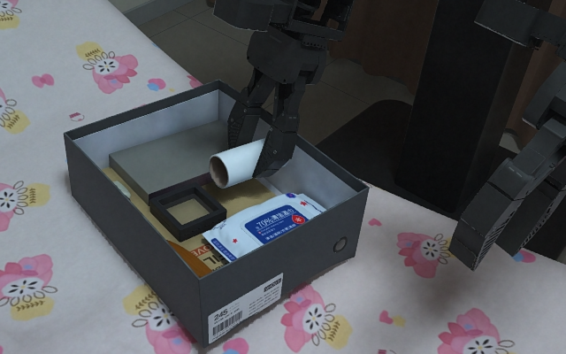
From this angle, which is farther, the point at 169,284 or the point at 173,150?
the point at 173,150

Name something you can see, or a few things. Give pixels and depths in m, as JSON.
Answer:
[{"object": "white paper roll", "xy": [237, 166], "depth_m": 0.748}, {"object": "dark grey box", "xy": [313, 245], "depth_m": 0.692}]

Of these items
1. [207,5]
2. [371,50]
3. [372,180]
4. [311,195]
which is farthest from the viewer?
[207,5]

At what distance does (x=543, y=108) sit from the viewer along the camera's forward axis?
0.459 m

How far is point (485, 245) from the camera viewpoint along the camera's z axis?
0.481 m

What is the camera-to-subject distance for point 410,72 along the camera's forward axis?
2.081 m

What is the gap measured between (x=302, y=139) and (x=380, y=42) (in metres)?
1.390

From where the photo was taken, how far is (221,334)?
0.656 m

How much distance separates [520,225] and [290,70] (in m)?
0.298

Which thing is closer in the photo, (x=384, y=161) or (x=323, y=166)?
(x=323, y=166)

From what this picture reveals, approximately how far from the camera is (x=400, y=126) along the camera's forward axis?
1.515 m

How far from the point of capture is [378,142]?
145.8cm

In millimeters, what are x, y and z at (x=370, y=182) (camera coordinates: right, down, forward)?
(194, 13, 1343)

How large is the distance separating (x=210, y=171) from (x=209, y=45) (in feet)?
5.294

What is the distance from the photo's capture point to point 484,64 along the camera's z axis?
107.2 cm

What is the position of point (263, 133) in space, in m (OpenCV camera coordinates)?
(-0.026, -0.061, 0.843)

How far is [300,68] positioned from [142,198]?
0.858 ft

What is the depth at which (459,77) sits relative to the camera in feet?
3.662
